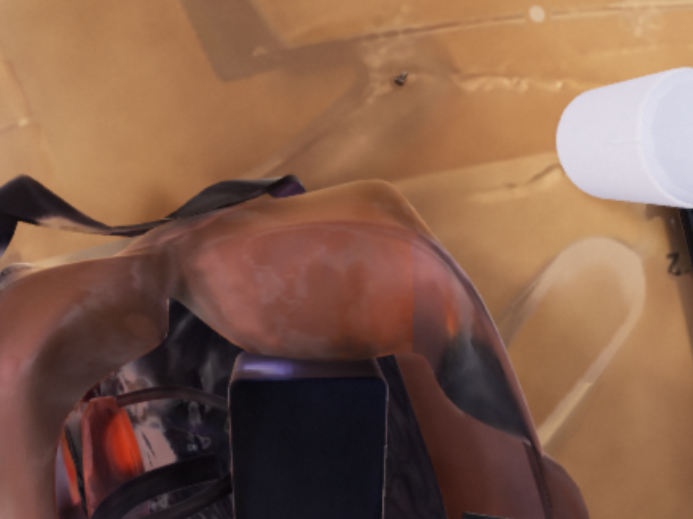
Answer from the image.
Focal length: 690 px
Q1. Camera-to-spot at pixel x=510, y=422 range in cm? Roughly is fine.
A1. 14 centimetres

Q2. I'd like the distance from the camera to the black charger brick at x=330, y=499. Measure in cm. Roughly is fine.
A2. 15 centimetres

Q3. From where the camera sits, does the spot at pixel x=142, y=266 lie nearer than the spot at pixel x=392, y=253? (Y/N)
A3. N

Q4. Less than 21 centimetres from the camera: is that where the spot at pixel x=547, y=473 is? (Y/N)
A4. Y

